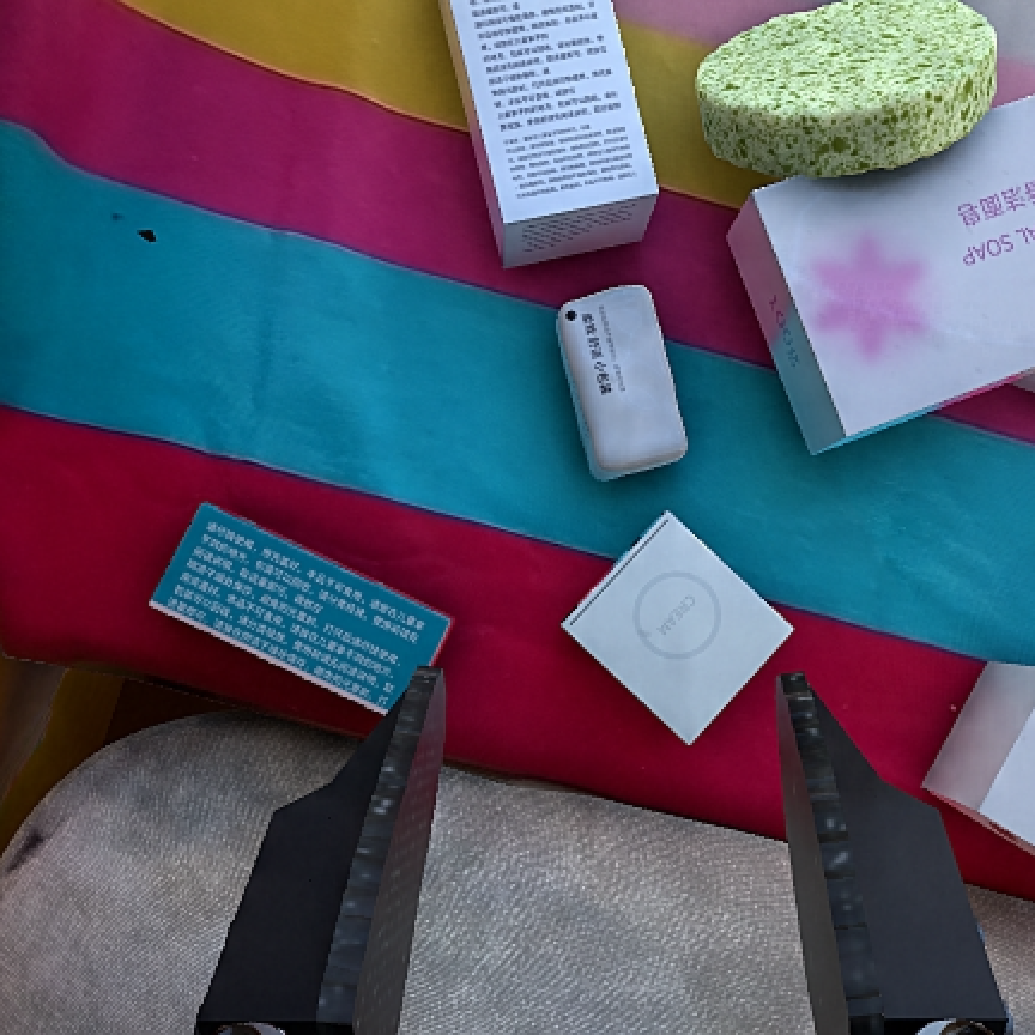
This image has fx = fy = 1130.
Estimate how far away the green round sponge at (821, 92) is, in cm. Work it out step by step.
Real size ≈ 7.3 cm
Edges: (699, 114), (996, 61)
Size in the image = sqrt((996 - 699)^2 + (114 - 61)^2) = 302 px
Distance = focal length * real size / size in the image = 1130 * 7.3 / 302 = 27.3 cm
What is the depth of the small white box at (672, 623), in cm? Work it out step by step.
Real size ≈ 4.5 cm
Edges: (610, 565), (741, 687)
Size in the image = sqrt((741 - 610)^2 + (687 - 565)^2) = 179 px
Distance = focal length * real size / size in the image = 1130 * 4.5 / 179 = 28.4 cm
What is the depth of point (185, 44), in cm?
30.4
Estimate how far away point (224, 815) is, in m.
0.300
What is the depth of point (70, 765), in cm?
40.4
